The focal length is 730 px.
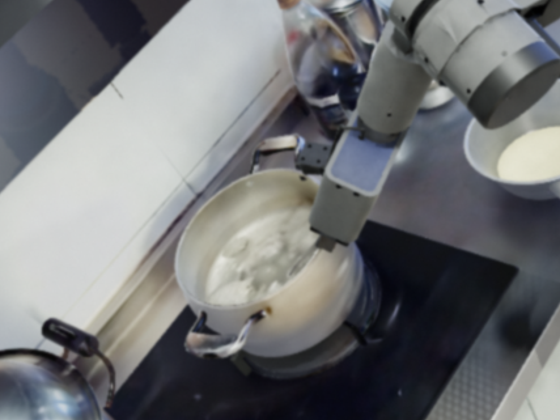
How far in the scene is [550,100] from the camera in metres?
0.958

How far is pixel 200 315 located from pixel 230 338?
0.067 metres

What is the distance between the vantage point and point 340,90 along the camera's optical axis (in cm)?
107.2

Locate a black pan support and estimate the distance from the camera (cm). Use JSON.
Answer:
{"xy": [356, 332], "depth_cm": 86.0}

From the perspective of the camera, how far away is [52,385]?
67.4cm

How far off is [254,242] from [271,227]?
0.031m

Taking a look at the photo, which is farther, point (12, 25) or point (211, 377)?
point (211, 377)

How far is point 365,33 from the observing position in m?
1.135

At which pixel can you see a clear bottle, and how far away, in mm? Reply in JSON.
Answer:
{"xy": [327, 49], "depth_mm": 1063}

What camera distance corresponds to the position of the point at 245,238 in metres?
0.965

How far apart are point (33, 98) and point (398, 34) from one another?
0.263m

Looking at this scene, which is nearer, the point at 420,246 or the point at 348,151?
the point at 348,151

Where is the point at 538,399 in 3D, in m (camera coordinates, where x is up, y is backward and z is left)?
(-0.236, -0.916, -0.322)

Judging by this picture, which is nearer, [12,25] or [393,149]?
[12,25]

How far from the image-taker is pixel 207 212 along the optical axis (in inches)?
37.11

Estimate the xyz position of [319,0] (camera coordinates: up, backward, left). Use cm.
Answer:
(31.8, -111.6, -6.1)

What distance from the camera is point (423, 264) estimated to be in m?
0.926

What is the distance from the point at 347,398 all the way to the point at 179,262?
258 millimetres

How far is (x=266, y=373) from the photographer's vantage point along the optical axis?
3.003 feet
